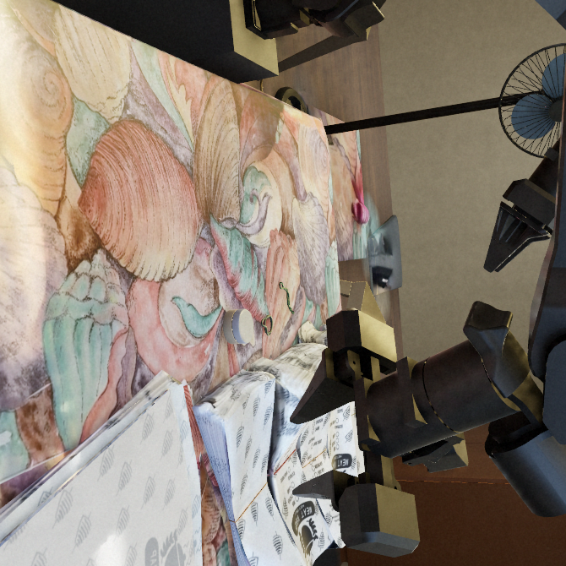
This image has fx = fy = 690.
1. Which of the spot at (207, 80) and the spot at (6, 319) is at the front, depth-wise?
spot at (6, 319)
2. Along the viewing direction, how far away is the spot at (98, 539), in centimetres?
52.4
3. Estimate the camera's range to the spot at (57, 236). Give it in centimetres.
53.8
